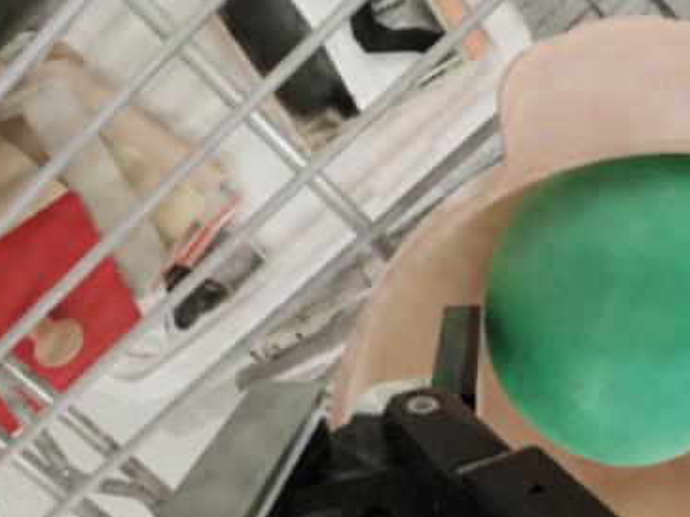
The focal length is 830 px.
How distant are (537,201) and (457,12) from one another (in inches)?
16.52

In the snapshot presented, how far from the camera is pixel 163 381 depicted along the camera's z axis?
704mm

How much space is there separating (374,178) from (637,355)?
0.495 m

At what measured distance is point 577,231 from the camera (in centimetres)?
13.4

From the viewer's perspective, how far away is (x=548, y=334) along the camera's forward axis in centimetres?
13.6

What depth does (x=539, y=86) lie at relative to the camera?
128 mm

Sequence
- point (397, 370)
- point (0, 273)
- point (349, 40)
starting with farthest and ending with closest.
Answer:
point (349, 40)
point (0, 273)
point (397, 370)

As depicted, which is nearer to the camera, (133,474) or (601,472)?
(601,472)

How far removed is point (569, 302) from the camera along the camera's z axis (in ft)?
0.435

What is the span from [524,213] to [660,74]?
0.036 meters

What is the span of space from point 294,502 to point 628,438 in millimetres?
60

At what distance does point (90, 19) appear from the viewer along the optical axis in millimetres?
630

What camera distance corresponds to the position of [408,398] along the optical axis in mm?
121

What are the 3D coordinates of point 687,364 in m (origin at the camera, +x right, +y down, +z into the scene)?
(0.054, 0.017, 0.124)

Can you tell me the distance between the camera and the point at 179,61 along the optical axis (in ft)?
2.058

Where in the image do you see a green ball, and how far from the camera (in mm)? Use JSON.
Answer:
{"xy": [635, 309], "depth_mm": 125}

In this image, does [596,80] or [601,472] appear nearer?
[596,80]

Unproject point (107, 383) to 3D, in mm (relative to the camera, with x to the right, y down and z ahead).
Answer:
(-186, 100, 714)
